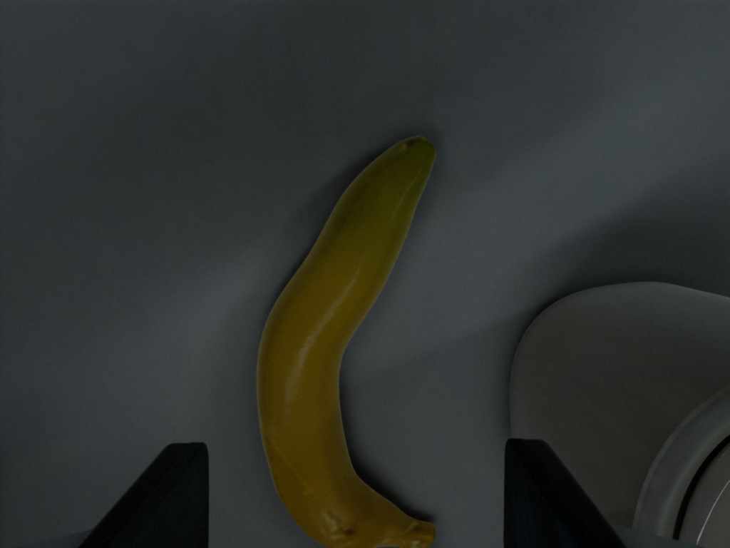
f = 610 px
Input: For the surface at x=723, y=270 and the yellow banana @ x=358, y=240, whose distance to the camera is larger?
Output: surface at x=723, y=270
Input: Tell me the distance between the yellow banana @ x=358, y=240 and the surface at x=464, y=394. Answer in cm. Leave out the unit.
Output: 10.2
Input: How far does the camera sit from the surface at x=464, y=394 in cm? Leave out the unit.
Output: 29.6
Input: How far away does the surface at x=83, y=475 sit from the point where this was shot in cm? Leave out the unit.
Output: 28.3
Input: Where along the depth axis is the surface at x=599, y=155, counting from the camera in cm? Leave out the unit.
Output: 28.3
